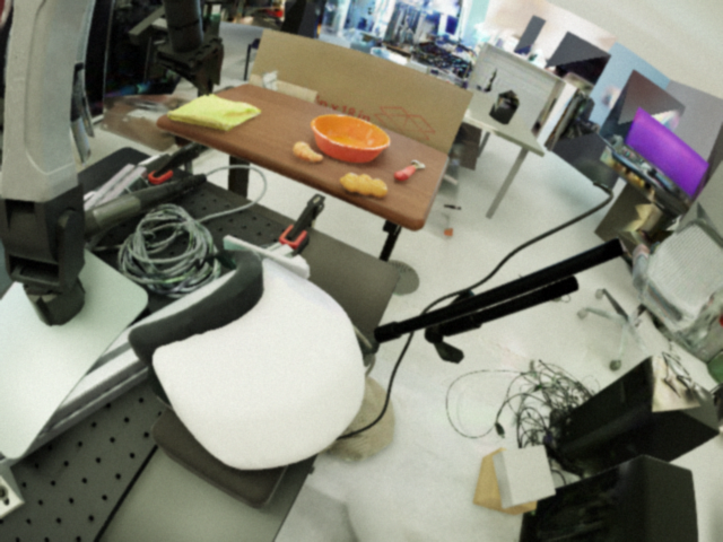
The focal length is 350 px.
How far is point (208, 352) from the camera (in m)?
0.200
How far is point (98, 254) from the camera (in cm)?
37.6
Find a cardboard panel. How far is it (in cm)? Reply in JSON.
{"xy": [351, 71], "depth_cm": 80.1}
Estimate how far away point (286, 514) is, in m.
0.259
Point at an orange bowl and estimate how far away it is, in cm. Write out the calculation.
Location: (358, 132)
Endpoints: (313, 130), (384, 147)
Apparent size = √((384 - 313)² + (147 - 130)²) = 73 px
True size ≈ 13.8 cm
Depth = focal length · true size / apparent size = 350 · 13.8 / 73 = 66.2 cm
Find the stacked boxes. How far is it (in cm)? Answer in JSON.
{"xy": [497, 487], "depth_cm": 88.8}
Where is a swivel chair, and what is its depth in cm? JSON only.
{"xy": [691, 267], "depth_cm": 114.9}
